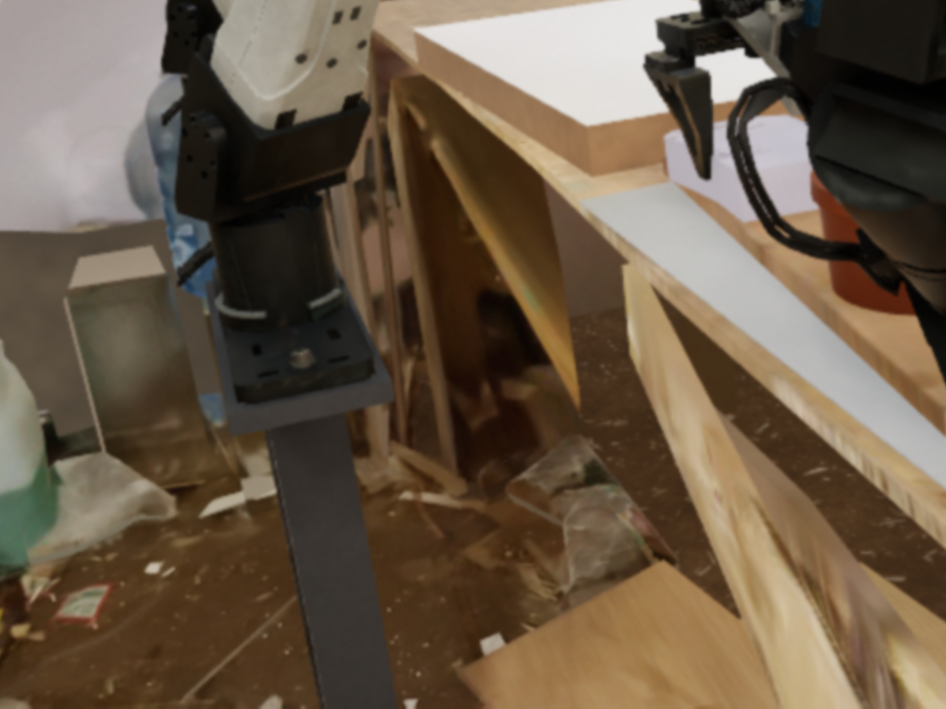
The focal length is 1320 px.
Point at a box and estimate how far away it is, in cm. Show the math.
Location: (124, 351)
Edges: (109, 252), (159, 475)
Apparent span = sqrt((159 - 109)^2 + (475 - 252)^2) = 229 px
Actual span ≈ 40.5 cm
Depth = focal length * actual span / apparent span = 1320 * 40.5 / 229 = 233.4 cm
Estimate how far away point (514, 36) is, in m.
1.344
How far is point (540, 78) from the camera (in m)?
1.136
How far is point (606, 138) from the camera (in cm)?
97.4
